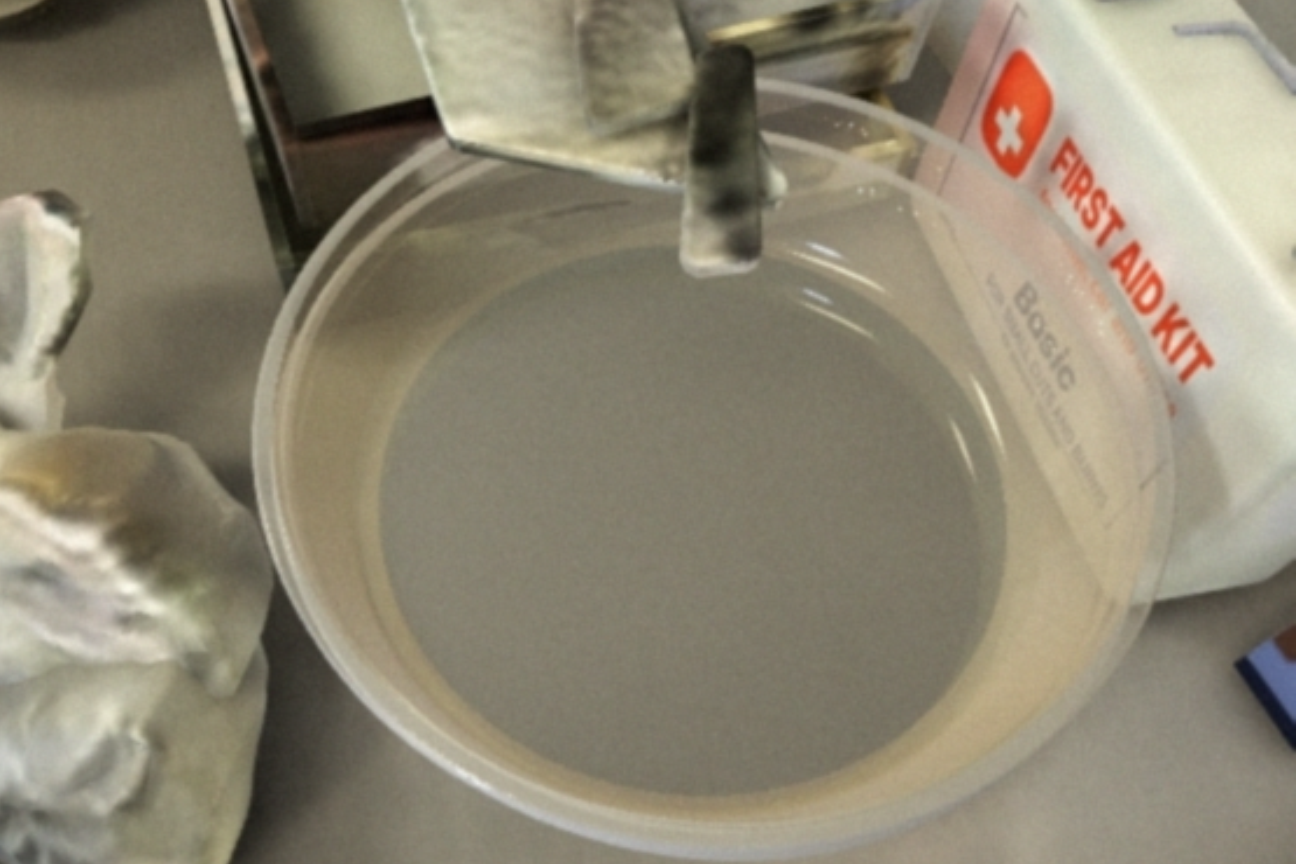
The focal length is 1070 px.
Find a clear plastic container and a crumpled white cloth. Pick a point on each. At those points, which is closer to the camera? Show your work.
Clear plastic container: at (566, 468), depth ≈ 37.0 cm
Crumpled white cloth: at (38, 573), depth ≈ 29.7 cm
Compare the depths: 29.7 < 37.0
Answer: crumpled white cloth
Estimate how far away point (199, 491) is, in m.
0.315
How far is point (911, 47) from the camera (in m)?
0.439
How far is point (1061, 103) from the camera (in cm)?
34.6
